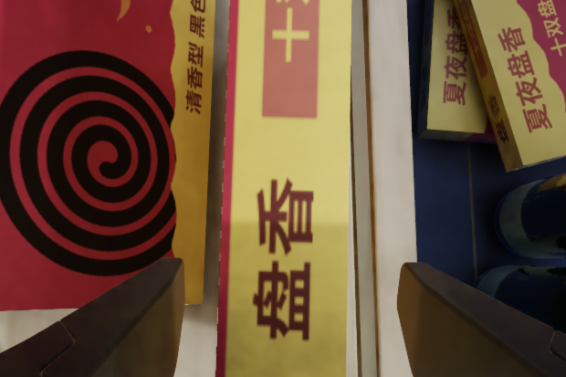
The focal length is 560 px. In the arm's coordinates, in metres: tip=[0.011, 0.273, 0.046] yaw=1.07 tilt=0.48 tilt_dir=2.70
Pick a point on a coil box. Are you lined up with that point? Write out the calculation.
Coil box: at (445, 80)
Going straight down, the gripper lands at: (280, 274)
Gap right in the image: about 0.096 m
Gap up in the image: about 0.112 m
Image right, in the arm's axes = (cos(yaw), sin(yaw)) = (cos(1.07), sin(1.07)) = (0.480, 0.877)
Image up, in the arm's axes = (-sin(yaw), cos(yaw)) = (-0.877, 0.480)
Move = gap right * image right + gap up * image up = 0.096 * (0.480, 0.877) + 0.112 * (-0.877, 0.480) = (-0.052, 0.138) m
New position = tip + move = (0.011, 0.273) + (-0.052, 0.138) = (-0.041, 0.411) m
Length of the move = sqrt((-0.052)^2 + 0.138^2) = 0.147 m
Lined up (within 0.02 m)? 0.147 >= 0.02, so no
